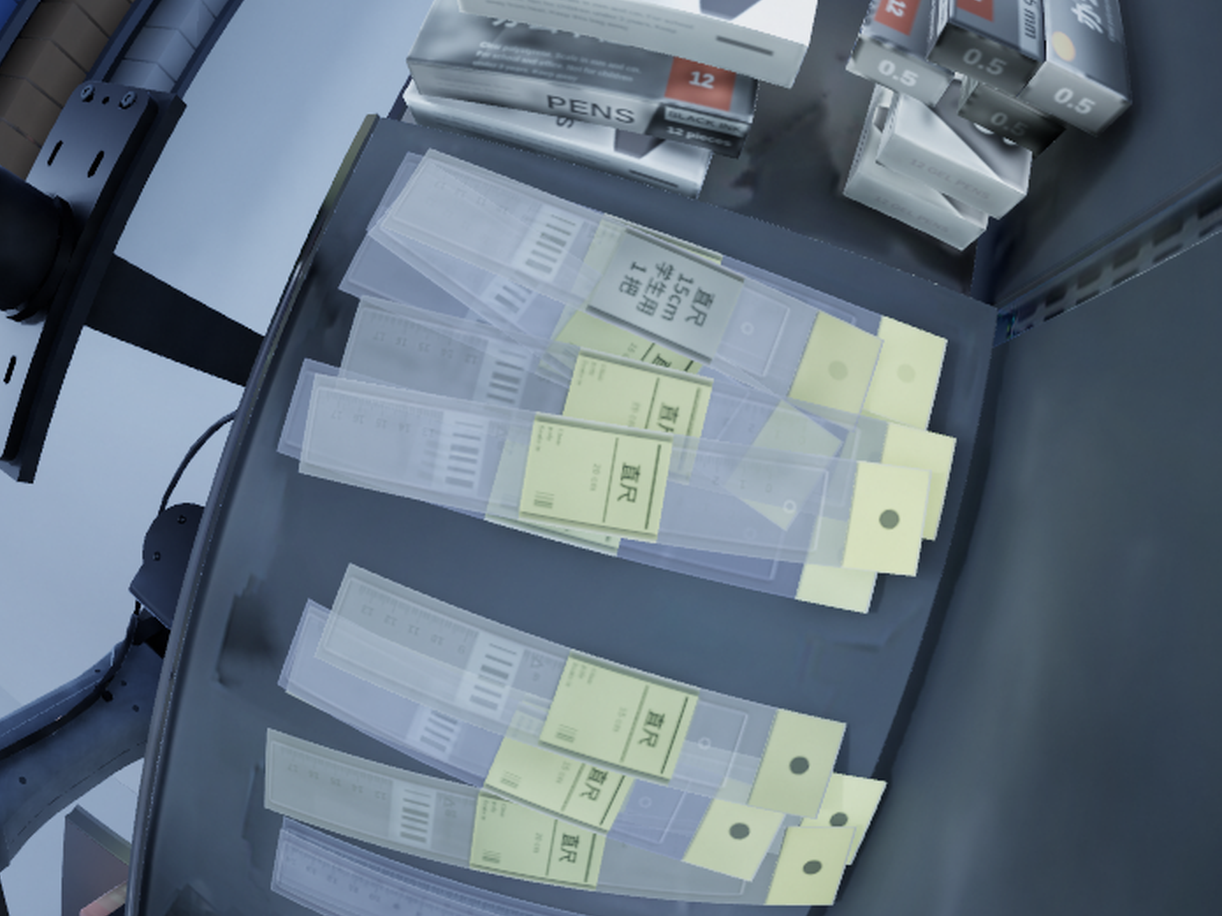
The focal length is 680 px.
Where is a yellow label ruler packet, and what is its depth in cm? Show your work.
Location: (521, 232)
Edges: (406, 182), (869, 383)
Span in the image = sqrt((869 - 406)**2 + (383 - 182)**2) = 505 px
Actual span ~ 20.8 cm
Depth = focal length * actual span / span in the image = 680 * 20.8 / 505 = 28.0 cm
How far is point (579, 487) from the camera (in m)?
0.250
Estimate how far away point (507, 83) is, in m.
0.263
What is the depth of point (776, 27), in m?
0.223
